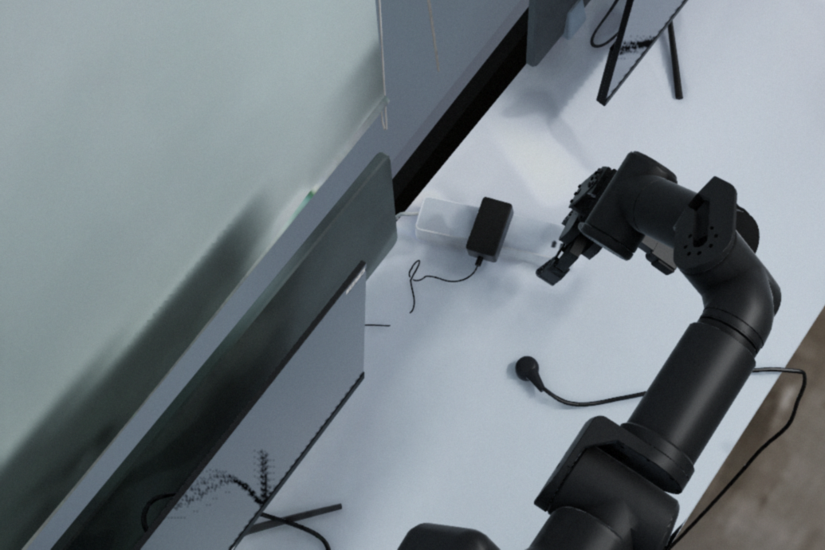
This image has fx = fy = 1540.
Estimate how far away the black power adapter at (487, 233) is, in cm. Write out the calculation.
Real size ~ 10.2 cm
Endpoints: (477, 265), (499, 200)
Size in the image = sqrt((499 - 477)**2 + (265 - 200)**2) = 69 px
Distance from the camera = focal length * real size / size in the image = 1540 * 10.2 / 69 = 227.7 cm
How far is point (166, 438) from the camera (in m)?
1.938
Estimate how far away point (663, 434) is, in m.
1.608
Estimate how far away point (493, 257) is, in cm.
226.5
